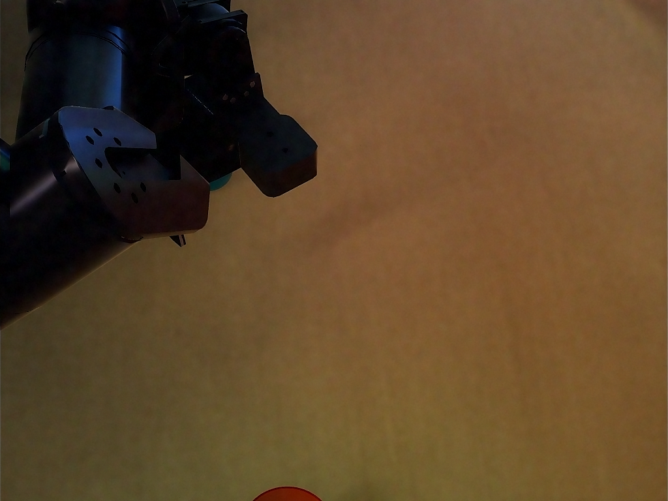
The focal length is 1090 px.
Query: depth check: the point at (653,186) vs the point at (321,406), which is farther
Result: the point at (653,186)
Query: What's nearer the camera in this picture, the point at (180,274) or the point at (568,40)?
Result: the point at (180,274)
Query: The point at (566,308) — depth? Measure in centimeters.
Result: 109.6 cm
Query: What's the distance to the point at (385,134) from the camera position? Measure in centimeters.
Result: 119.5 cm
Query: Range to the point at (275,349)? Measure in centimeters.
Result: 104.3 cm
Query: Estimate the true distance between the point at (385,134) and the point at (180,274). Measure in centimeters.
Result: 28.3 cm
